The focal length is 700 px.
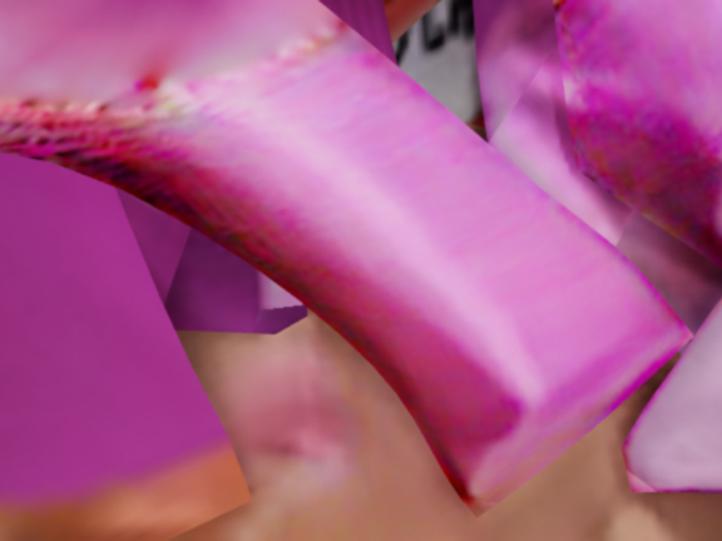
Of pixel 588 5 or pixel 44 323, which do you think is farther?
pixel 588 5

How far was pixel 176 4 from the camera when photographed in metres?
0.060

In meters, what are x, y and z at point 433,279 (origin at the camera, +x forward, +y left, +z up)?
(0.092, -0.010, -0.001)

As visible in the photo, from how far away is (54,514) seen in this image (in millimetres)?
87

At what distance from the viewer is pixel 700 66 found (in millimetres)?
97

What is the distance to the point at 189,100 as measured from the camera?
0.234ft

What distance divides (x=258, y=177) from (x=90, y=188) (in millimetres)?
20

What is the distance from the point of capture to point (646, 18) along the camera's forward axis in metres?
0.096

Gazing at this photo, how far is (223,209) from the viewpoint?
0.272ft

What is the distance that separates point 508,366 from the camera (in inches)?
3.85

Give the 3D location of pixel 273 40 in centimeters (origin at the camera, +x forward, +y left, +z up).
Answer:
(6.8, 0.9, 2.3)

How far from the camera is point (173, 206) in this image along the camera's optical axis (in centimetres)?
8.1

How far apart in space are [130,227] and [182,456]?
31 millimetres

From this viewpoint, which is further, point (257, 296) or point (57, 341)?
point (257, 296)

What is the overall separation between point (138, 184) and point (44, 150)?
1.2cm

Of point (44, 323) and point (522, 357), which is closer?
point (44, 323)

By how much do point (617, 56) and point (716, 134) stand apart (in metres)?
0.019
